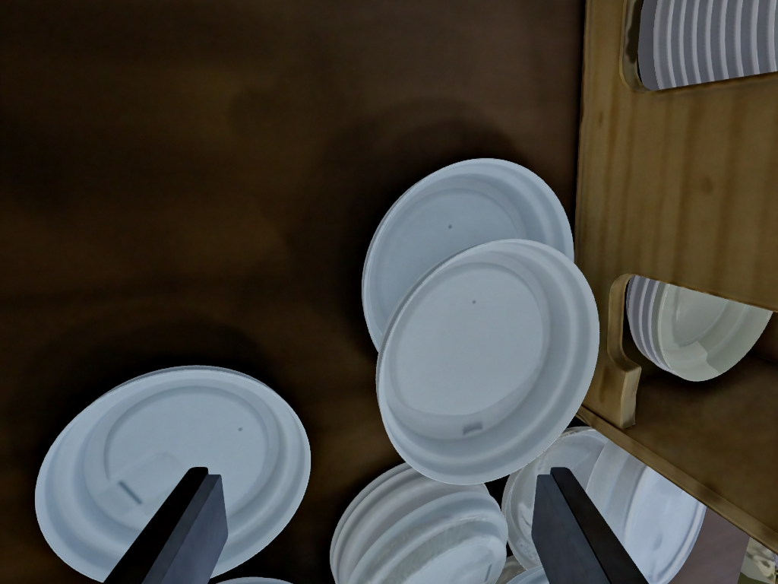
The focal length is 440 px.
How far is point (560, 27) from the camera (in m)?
0.17
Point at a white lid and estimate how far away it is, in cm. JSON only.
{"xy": [508, 379], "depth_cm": 17.6}
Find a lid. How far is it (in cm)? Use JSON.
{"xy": [716, 43], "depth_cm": 14.5}
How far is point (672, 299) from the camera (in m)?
0.21
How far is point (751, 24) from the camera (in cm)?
13.5
